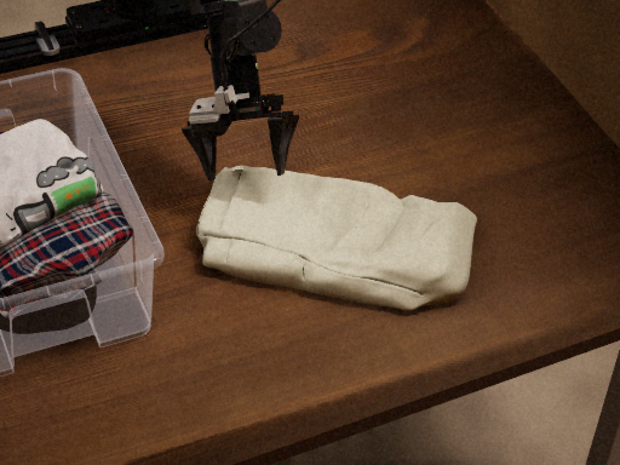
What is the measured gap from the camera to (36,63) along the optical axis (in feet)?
6.39

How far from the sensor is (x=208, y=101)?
1613 millimetres

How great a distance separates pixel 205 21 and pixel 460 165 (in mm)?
479

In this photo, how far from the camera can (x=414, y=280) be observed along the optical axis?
1.60 meters

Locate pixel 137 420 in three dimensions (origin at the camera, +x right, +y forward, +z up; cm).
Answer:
(-19.5, 148.6, -21.3)

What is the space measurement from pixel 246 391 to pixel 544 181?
0.55m

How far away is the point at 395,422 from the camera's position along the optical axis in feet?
7.95

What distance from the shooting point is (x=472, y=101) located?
191.9 centimetres

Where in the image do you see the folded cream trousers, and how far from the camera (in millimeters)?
[359, 252], 1651 millimeters

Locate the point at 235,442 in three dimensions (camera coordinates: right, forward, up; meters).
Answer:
(-0.083, 1.468, -0.235)

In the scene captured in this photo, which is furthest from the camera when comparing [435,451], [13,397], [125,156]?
[435,451]

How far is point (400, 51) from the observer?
2.00m

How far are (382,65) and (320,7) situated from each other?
0.17 metres

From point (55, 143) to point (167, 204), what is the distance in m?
0.23

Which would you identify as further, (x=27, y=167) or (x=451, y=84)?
(x=451, y=84)

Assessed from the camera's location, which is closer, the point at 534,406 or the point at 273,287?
the point at 273,287

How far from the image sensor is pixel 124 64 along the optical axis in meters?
1.96

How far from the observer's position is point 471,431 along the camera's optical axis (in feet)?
7.91
